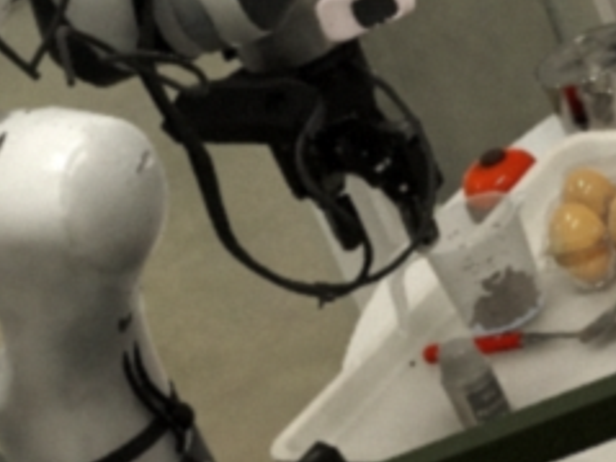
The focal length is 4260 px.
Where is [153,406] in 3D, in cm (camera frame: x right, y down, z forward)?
(-9.4, 10.6, 258.9)

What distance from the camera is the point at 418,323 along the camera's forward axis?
3282mm

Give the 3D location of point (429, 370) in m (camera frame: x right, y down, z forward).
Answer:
(0.092, 0.106, 3.241)

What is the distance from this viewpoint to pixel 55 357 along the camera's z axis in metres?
2.54

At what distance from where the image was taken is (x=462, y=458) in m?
2.12

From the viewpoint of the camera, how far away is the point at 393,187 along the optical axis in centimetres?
298.6

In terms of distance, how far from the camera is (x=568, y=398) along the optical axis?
2124 millimetres

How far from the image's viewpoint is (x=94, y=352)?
255.2 centimetres

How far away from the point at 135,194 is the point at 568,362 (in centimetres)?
74.6

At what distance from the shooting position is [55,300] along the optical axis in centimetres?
251.2

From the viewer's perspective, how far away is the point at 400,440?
3.16 meters

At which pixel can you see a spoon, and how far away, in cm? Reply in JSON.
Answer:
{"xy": [483, 347], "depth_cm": 321.6}

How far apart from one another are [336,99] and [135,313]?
429 millimetres
